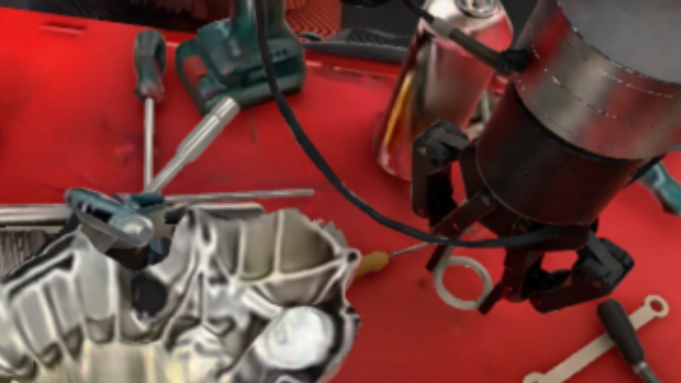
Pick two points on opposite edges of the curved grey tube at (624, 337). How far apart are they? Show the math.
Real size ≈ 5.0 cm
Opposite edges: (604, 301), (638, 362)
Size in the image = √((638 - 604)² + (362 - 301)²) = 70 px
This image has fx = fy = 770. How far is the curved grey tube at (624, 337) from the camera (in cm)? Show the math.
Distance from the camera = focal length · real size / size in the image = 770 · 5.0 / 70 = 55.0 cm
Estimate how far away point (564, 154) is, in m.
0.350
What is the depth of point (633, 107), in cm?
31.1
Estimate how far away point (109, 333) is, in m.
0.456
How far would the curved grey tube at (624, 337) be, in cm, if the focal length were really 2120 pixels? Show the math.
Distance from the camera = focal length · real size / size in the image = 2120 · 5.0 / 70 = 151.4 cm
